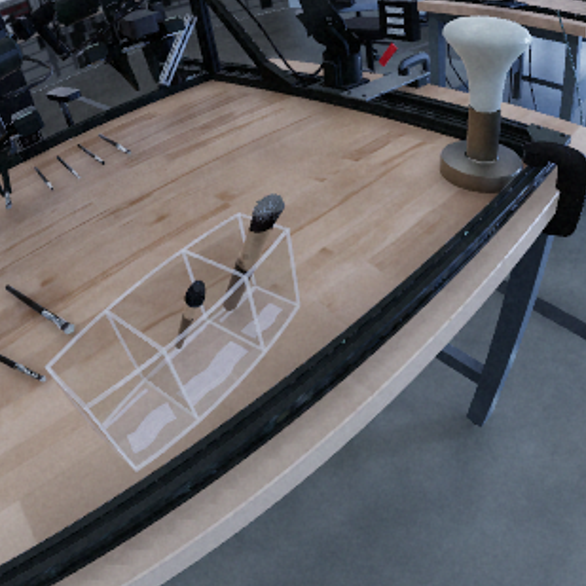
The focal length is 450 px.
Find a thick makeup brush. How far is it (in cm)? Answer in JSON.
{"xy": [256, 238], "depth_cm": 26.3}
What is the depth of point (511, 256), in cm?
36.2
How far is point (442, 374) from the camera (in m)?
1.100
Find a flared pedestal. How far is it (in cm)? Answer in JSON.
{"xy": [469, 169], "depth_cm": 43.9}
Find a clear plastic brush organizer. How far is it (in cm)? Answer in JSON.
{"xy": [135, 408], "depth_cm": 23.5}
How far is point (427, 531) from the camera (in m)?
0.780
